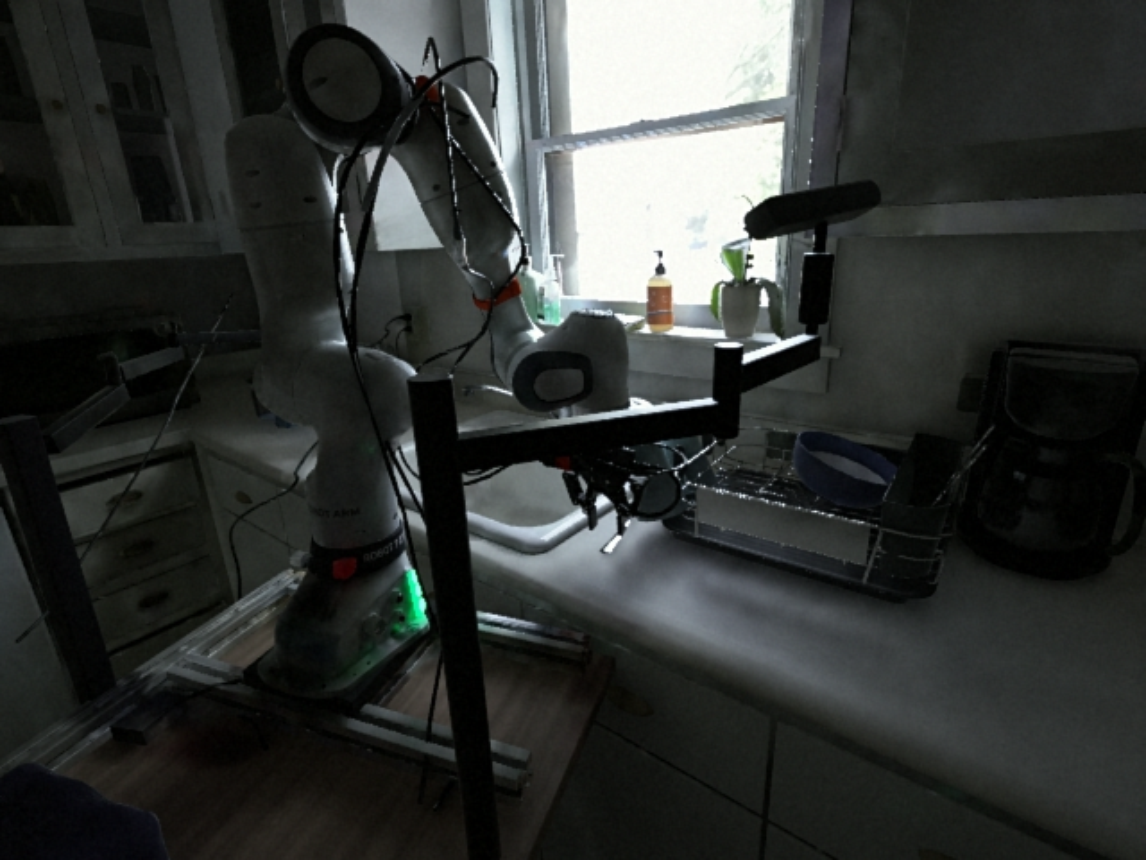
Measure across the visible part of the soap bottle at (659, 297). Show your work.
Actual size ~ 12.6 cm
Edges: (659, 274), (659, 331)
Size in the image = 331 - 274 = 57 px
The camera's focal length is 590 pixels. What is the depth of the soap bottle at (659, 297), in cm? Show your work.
Distance from the camera = focal length * actual size / size in the image = 590 * 12.6 / 57 = 130.4 cm
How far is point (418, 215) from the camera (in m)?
1.489
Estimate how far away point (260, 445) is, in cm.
150.9
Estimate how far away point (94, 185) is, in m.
1.650
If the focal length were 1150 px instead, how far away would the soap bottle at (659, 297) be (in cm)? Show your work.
Distance from the camera = focal length * actual size / size in the image = 1150 * 12.6 / 57 = 254.2 cm
